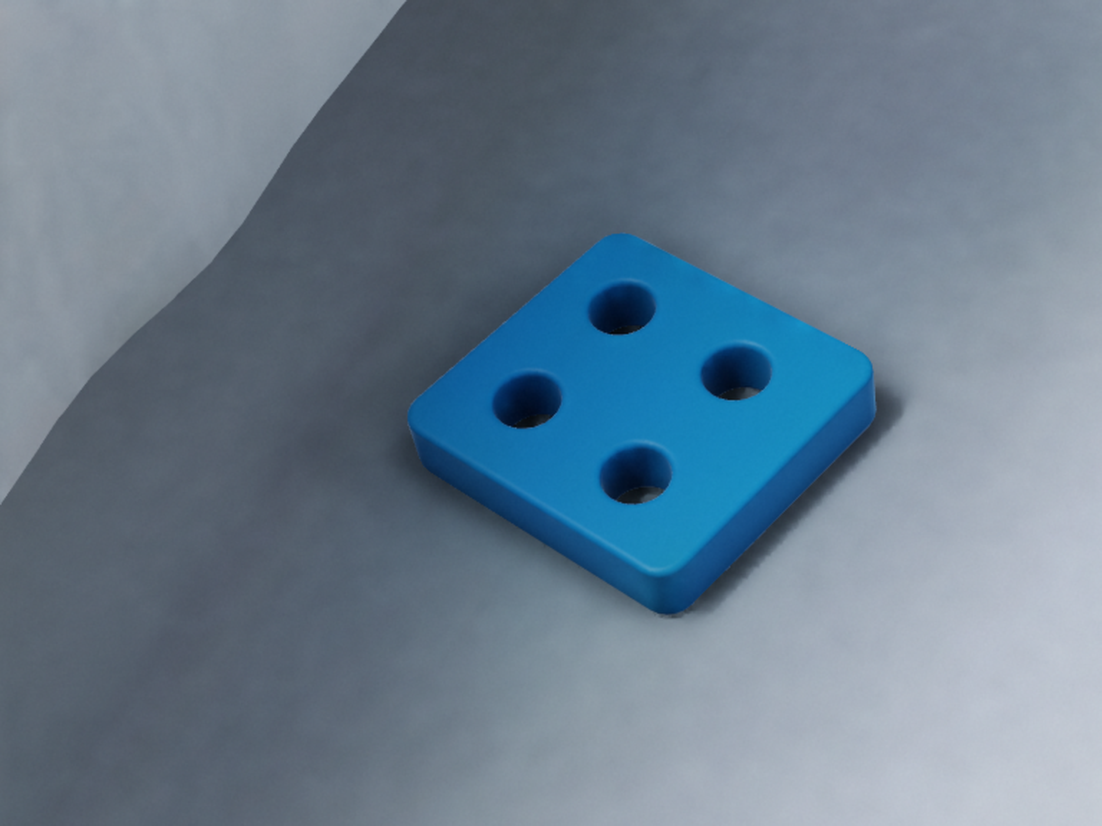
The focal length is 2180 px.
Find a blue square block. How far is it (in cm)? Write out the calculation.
Position in the image: (712, 485)
Edge pixels: (503, 323), (791, 503)
Size in pixels = √((791 − 503)² + (503 − 323)²) = 340 px
Real size ≈ 4.8 cm
Depth = focal length × real size ÷ size in pixels = 2180 × 4.8 ÷ 340 = 30.8 cm
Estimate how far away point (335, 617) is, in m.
0.29
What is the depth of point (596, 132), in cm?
33.9
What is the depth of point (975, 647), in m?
0.27
